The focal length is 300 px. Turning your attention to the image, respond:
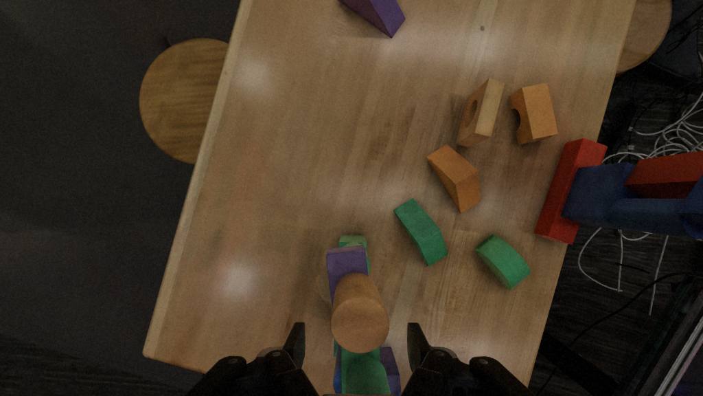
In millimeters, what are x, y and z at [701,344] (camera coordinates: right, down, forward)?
(636, 265, 538)

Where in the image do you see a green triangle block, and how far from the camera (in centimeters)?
(415,217), 43.6 centimeters

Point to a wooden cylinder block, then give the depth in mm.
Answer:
(371, 326), 199 mm

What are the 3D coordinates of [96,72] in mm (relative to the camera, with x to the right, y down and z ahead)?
(-1240, -609, 1439)

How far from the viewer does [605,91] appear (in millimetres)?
461

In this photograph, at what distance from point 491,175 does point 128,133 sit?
1.645 meters

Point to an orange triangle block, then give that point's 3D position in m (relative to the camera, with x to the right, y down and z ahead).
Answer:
(441,159), at (0.135, -0.057, 0.444)

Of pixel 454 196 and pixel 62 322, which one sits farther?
pixel 62 322

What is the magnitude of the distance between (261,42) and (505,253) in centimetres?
48.6

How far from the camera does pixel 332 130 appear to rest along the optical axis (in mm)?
463

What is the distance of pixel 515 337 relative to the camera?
1.515 feet

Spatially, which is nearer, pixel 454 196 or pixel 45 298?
pixel 454 196

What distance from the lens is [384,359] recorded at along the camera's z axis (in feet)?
1.394

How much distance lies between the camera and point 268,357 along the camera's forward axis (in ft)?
0.457

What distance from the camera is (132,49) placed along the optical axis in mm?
1434

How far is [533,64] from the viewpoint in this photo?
0.461 metres

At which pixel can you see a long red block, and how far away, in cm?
(556, 200), 43.4 cm

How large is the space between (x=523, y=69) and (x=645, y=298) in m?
1.636

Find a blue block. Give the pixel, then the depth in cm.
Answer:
(649, 214), 30.0 cm

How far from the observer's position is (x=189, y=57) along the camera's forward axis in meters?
0.768

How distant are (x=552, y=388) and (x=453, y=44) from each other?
170.1 cm

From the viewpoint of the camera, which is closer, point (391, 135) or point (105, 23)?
point (391, 135)
